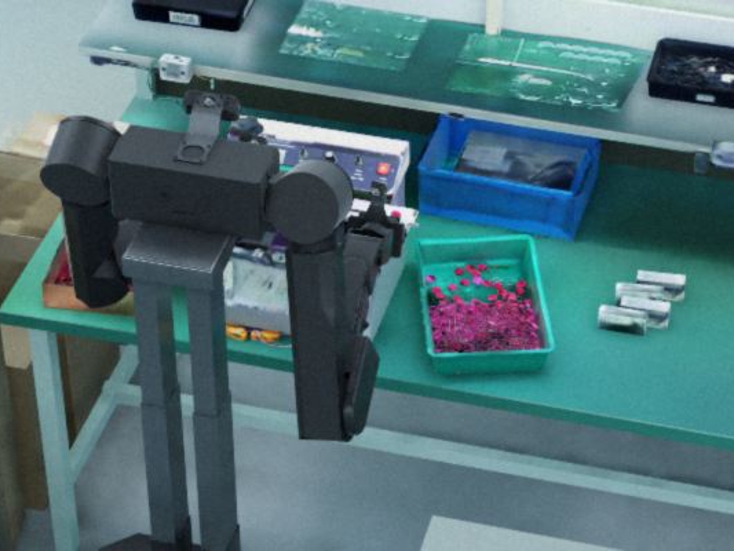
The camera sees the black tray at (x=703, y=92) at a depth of 4.32 meters.
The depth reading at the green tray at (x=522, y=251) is 4.42 meters.
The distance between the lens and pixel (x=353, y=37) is 4.54 meters.
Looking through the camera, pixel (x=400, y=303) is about 4.34 meters away.
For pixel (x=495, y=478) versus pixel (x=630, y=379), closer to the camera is pixel (x=630, y=379).
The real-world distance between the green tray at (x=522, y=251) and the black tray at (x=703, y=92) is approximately 0.48 meters.
